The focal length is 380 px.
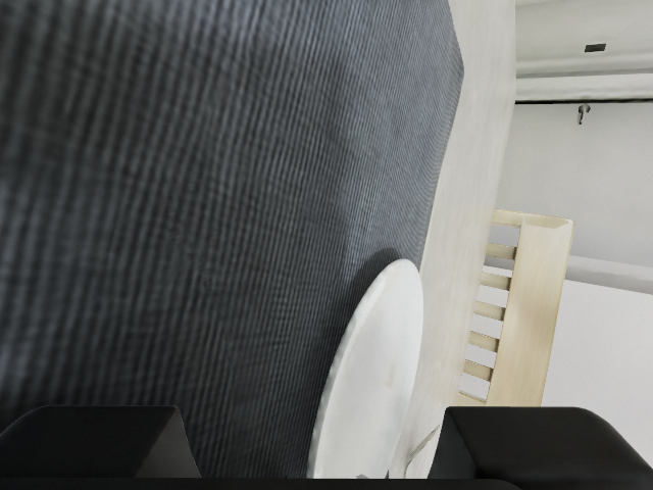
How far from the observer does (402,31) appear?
0.582 ft

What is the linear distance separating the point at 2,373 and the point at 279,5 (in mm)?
100

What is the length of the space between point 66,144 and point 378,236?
147mm

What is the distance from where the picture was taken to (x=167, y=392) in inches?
3.50

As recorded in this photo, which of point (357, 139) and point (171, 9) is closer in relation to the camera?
point (171, 9)

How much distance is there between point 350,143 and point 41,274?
113 mm

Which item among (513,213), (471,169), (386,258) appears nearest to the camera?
(386,258)

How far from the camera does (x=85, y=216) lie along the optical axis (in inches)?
2.61

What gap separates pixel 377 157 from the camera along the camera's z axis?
0.573 ft

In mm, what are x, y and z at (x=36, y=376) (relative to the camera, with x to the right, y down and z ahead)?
(-48, 22, 64)

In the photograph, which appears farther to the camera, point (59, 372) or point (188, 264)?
point (188, 264)

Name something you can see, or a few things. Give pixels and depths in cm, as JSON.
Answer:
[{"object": "chair", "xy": [525, 381], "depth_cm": 74.7}, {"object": "white plate", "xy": [378, 385], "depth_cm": 19.8}]

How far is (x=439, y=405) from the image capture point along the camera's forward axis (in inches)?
19.35

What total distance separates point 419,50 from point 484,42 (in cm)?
21.4

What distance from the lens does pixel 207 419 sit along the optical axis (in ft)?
0.336

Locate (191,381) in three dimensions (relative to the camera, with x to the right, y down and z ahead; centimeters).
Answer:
(-3.4, 3.4, 9.5)

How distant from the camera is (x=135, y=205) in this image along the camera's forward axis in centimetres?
7.4

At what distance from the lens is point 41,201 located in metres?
0.060
